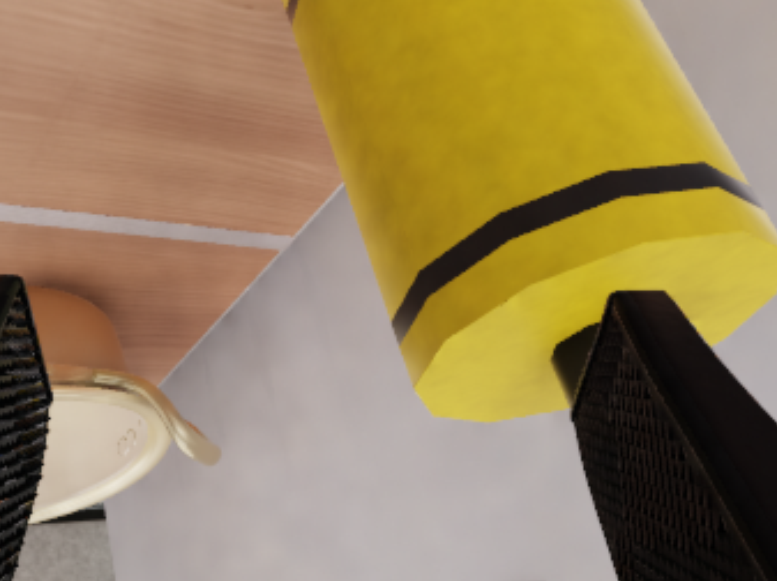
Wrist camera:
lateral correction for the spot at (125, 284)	Left.
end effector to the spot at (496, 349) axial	0.058 m.
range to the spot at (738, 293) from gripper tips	0.129 m.
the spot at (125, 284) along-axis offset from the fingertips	0.278 m.
